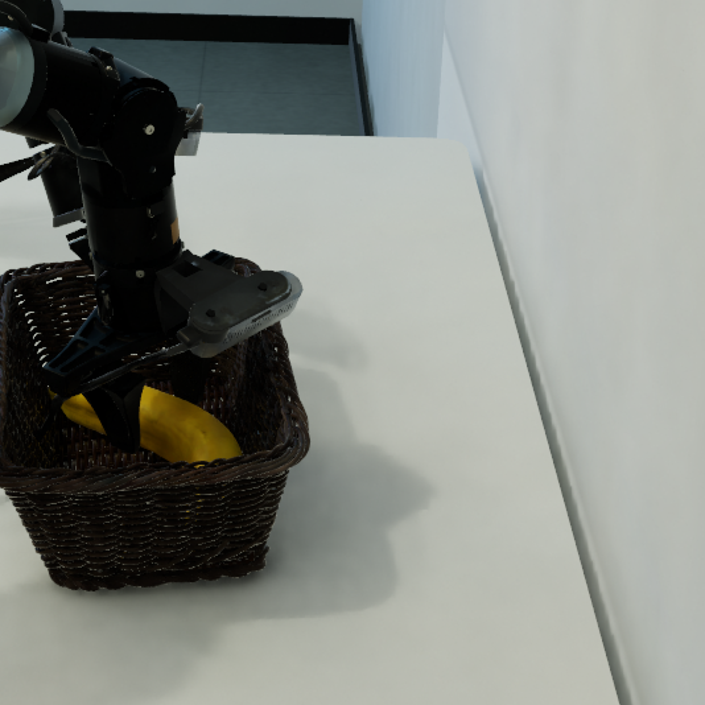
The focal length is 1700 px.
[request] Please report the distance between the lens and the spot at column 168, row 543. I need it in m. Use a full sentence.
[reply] From where the picture was taken, the spot at column 168, row 543 is about 1.033 meters away.
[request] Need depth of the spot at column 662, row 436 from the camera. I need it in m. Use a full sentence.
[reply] The distance from the camera to the spot at column 662, row 436 is 0.937 meters.
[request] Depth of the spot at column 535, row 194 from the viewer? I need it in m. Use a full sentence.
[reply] From where the picture was taken, the spot at column 535, row 194 is about 1.385 meters away.
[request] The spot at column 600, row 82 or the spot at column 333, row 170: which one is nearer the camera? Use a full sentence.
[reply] In this photo, of the spot at column 600, row 82 and the spot at column 333, row 170, the one closer to the camera is the spot at column 600, row 82.
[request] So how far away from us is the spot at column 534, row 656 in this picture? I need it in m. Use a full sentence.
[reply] The z-distance from the camera to the spot at column 534, row 656 is 1.013 meters.
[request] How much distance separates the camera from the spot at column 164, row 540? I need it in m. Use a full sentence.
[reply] The image puts the spot at column 164, row 540 at a depth of 1.033 meters.
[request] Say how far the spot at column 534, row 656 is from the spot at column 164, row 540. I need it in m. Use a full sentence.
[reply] The direct distance between the spot at column 534, row 656 and the spot at column 164, row 540 works out to 0.232 meters.
